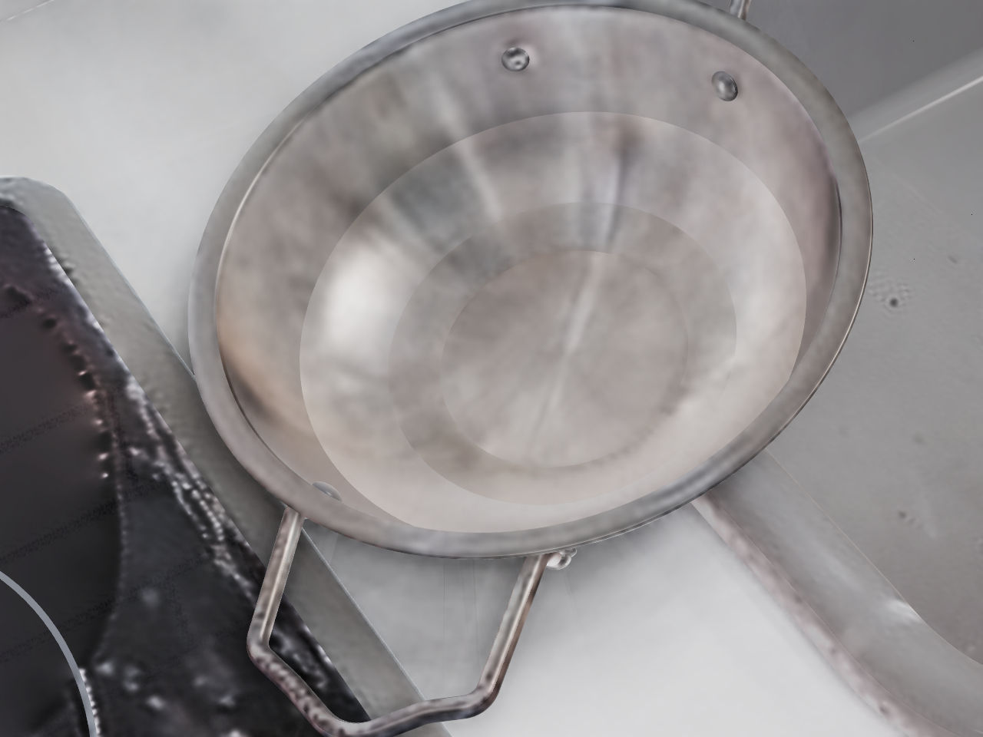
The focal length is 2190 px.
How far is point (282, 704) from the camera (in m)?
0.299
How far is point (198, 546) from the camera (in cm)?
31.6
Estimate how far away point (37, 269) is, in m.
0.352
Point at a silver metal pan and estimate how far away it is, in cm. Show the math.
Pixel: (415, 375)
Endpoints: (284, 503), (777, 41)
Span in pixels = sqrt((777 - 284)^2 + (503 - 41)^2) = 676 px
Physical span: about 9.7 cm
Distance = focal length * physical span / span in pixels = 2190 * 9.7 / 676 = 31.4 cm
